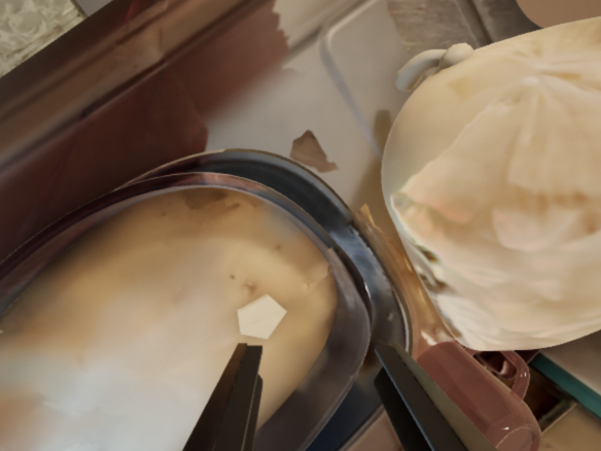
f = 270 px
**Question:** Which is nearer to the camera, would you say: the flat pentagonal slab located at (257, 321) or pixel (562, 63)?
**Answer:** Going with pixel (562, 63).

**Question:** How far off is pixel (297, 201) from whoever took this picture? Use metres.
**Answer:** Pixel (297, 201) sits about 0.333 m away.

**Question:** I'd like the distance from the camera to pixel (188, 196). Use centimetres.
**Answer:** Approximately 20.2 cm.

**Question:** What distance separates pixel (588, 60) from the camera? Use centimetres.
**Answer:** 12.1 cm or so.

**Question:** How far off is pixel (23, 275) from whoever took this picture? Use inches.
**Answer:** Estimated at 6.7 in.

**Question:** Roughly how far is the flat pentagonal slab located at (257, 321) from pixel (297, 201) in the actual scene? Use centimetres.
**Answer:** Roughly 15.7 cm in a straight line.

